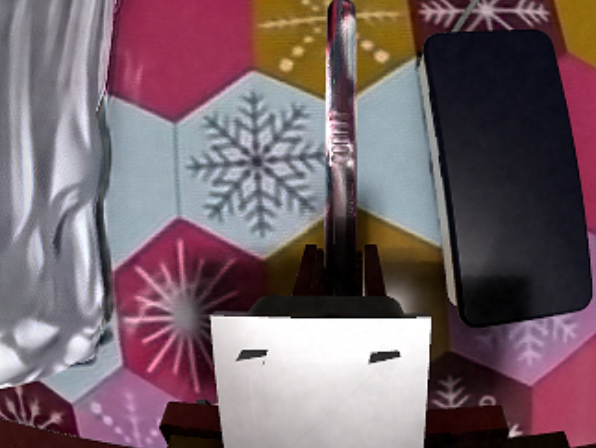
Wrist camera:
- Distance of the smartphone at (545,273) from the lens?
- The smartphone at (545,273) sits about 19.2cm away.
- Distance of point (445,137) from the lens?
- Point (445,137) sits about 20.3cm away.
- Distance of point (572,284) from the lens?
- Point (572,284) sits about 19.0cm away.
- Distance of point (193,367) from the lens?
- Point (193,367) sits about 25.7cm away.
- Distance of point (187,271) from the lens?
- Point (187,271) sits about 26.0cm away.
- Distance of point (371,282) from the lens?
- Point (371,282) sits about 13.2cm away.
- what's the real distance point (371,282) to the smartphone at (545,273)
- My estimate is 11.3cm.
